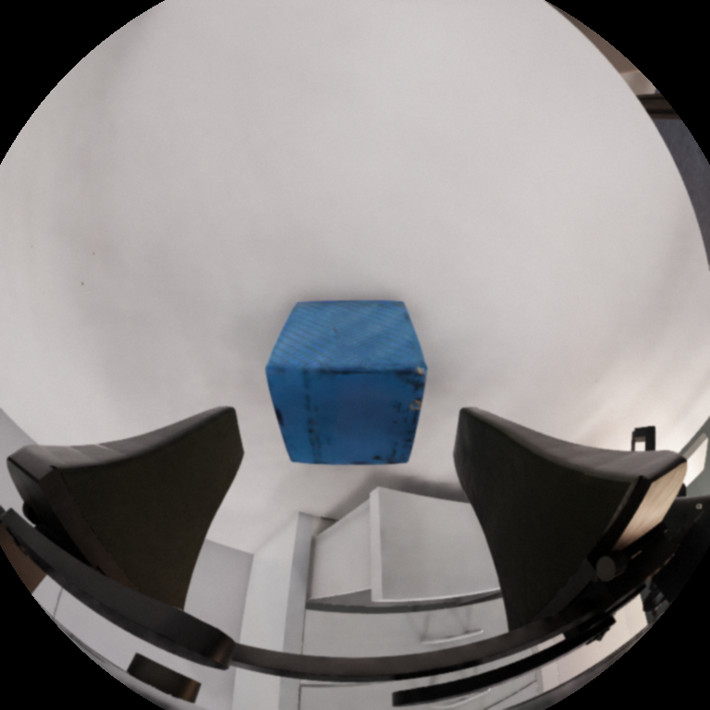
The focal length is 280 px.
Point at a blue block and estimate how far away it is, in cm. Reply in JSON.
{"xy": [324, 369], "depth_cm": 7.9}
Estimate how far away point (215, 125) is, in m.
0.07
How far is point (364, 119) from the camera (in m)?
0.08
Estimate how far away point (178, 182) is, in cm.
8.8
